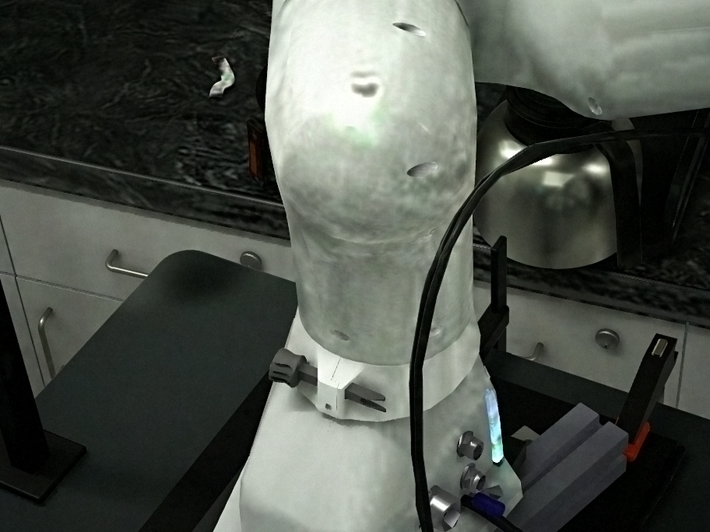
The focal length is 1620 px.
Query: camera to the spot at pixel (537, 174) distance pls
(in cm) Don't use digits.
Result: One hundred fifty-two centimetres
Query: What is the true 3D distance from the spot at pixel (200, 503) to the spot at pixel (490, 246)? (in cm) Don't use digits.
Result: Fifty-four centimetres
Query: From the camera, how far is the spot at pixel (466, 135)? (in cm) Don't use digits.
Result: Eighty-one centimetres
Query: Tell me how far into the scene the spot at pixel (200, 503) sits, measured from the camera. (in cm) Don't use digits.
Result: One hundred sixteen centimetres
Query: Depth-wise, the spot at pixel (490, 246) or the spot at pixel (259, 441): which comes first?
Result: The spot at pixel (259, 441)
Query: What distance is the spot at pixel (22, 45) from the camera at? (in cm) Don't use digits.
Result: One hundred ninety-four centimetres
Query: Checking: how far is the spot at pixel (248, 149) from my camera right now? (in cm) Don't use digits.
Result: One hundred sixty-nine centimetres
